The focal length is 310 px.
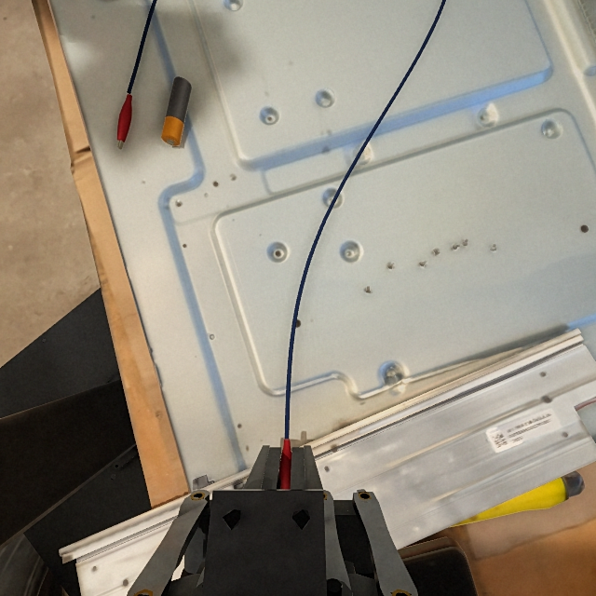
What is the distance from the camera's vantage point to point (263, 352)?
0.23 m

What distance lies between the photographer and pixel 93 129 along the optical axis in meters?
0.24

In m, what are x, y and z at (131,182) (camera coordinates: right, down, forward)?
(-0.131, -0.090, 0.242)

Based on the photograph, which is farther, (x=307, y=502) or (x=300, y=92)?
(x=300, y=92)

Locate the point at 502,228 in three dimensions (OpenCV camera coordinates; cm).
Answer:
(16.1, -5.5, 24.2)

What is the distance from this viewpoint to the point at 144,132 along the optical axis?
0.24 meters

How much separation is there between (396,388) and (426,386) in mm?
23

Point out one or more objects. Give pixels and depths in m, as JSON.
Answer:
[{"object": "red alligator clip", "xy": [122, 129], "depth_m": 0.240}]

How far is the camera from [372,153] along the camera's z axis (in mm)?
249

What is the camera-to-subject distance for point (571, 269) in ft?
0.79

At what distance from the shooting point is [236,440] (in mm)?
229

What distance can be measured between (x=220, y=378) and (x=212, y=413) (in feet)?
0.09

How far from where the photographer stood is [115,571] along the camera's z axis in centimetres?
21.1

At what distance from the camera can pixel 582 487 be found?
24.4 centimetres

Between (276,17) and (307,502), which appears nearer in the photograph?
(307,502)

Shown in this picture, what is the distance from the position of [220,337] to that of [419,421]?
16.0 centimetres

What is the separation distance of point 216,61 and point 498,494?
386mm

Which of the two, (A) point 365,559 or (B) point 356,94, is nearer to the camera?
(A) point 365,559
